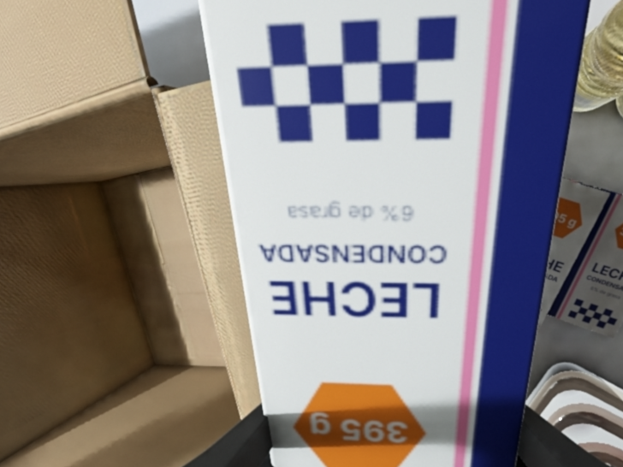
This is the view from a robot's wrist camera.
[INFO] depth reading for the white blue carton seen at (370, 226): 0.065 meters
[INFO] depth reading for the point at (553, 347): 0.311 meters
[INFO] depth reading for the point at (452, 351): 0.068 meters
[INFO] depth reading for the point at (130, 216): 0.532 meters
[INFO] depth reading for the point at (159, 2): 0.448 meters
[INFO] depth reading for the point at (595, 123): 0.266 meters
